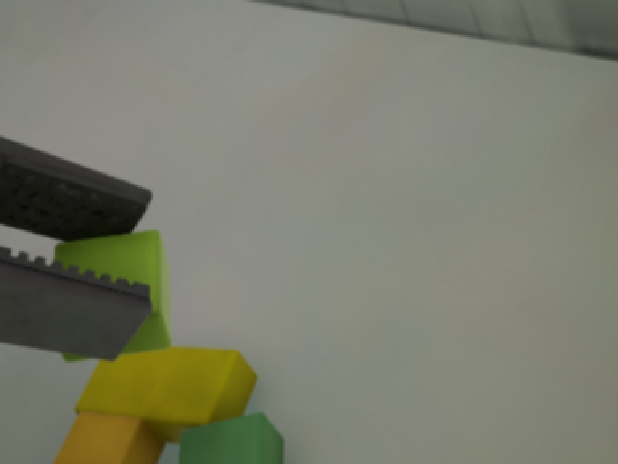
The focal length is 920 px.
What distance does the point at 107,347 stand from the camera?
22.5 centimetres

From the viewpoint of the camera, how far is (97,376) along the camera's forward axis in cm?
31.9

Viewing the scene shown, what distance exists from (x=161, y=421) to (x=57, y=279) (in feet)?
0.329

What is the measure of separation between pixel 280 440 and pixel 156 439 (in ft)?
0.149

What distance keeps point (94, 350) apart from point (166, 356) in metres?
0.087

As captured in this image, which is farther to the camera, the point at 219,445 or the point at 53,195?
the point at 219,445

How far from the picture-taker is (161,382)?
0.304 meters

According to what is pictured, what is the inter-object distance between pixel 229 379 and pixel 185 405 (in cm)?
1.6

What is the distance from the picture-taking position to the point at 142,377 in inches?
12.17

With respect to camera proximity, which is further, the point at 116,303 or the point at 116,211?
the point at 116,211

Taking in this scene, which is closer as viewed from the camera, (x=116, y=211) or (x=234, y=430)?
(x=116, y=211)

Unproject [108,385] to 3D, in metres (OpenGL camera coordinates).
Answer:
(-0.069, -0.053, -0.313)

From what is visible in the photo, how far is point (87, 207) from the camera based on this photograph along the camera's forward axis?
237mm

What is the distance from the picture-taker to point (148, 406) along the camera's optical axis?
0.980 ft

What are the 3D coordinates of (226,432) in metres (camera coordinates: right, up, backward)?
(-0.025, -0.061, -0.278)

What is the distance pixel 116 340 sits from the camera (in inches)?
8.80

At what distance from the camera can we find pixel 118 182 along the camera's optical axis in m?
0.238

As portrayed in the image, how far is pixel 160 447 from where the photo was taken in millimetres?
304

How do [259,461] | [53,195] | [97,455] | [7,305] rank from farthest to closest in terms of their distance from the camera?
[97,455] → [259,461] → [53,195] → [7,305]

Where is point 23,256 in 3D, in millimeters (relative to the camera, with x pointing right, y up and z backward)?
(-65, -6, -206)

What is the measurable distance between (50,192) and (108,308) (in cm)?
3.9

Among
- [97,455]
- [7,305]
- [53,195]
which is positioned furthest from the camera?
[97,455]

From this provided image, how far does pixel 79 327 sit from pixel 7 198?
41 mm
